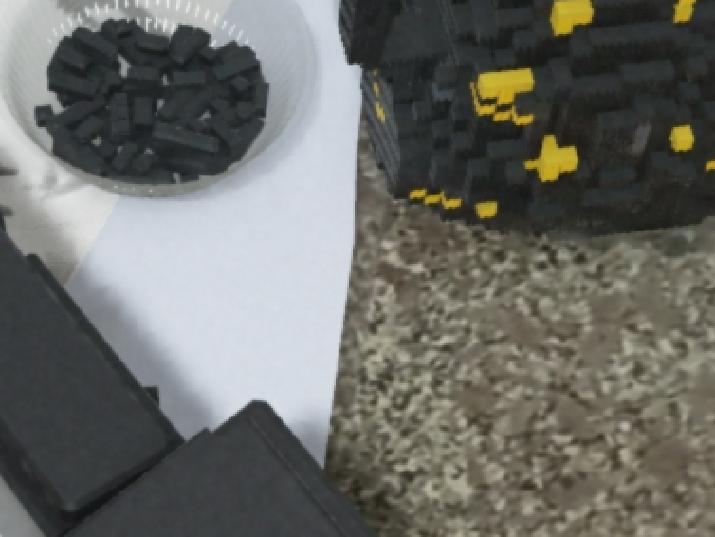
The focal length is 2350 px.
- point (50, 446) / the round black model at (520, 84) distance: 0.30 metres.
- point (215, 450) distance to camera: 0.75 metres.
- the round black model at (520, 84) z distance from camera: 0.97 metres.
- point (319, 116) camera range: 1.09 metres.
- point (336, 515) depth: 0.74 metres.
